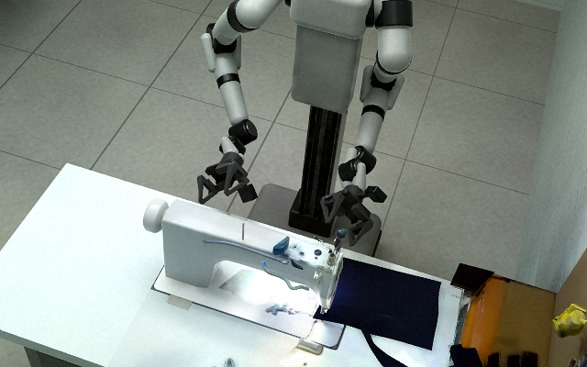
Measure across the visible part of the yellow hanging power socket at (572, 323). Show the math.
Physical size ≈ 5.1 cm
Endpoints: (563, 312), (580, 332)
Size in the image = √((580 − 563)² + (332 − 312)²) = 26 px
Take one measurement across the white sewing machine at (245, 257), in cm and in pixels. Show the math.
Physical size ≈ 42.9 cm
Endpoints: (162, 237), (338, 279)
Size in the image = √((338 − 162)² + (279 − 237)²) = 181 px
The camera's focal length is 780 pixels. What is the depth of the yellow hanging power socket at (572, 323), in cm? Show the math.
Depth = focal length × physical size / size in the image = 780 × 5.1 / 26 = 153.0 cm
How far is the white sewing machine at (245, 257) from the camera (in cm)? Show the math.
Depth = focal length × physical size / size in the image = 780 × 42.9 / 181 = 184.9 cm
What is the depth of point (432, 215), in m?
3.147
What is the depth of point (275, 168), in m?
3.258
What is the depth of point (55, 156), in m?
3.216
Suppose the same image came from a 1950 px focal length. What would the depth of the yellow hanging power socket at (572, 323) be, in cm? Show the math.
Depth = focal length × physical size / size in the image = 1950 × 5.1 / 26 = 382.5 cm
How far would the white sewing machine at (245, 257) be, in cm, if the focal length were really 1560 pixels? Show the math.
Depth = focal length × physical size / size in the image = 1560 × 42.9 / 181 = 369.7 cm
